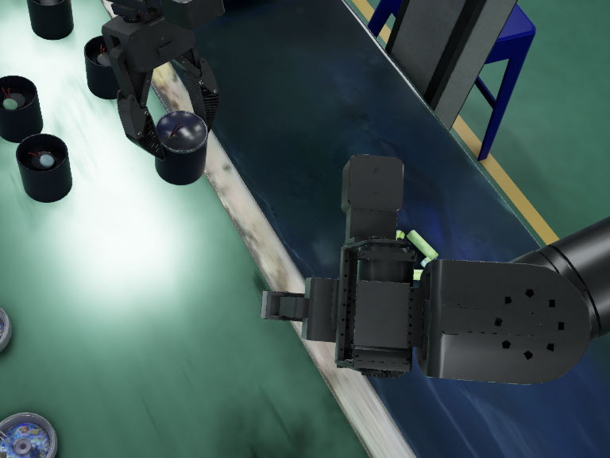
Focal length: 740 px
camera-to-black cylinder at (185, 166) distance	0.880 m
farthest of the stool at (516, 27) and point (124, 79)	the stool at (516, 27)
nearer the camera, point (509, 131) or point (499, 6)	point (499, 6)
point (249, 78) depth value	1.146 m
